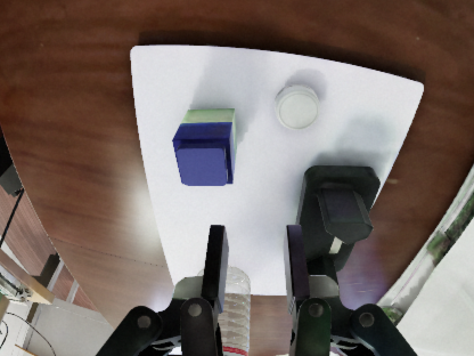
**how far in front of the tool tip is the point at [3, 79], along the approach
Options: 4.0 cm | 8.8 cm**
8.8 cm

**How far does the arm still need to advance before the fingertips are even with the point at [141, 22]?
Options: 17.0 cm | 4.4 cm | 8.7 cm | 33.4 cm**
8.7 cm

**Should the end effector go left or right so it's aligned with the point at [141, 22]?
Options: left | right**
left

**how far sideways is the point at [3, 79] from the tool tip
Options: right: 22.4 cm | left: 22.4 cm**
left: 22.4 cm

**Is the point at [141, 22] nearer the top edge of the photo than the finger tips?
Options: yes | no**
yes

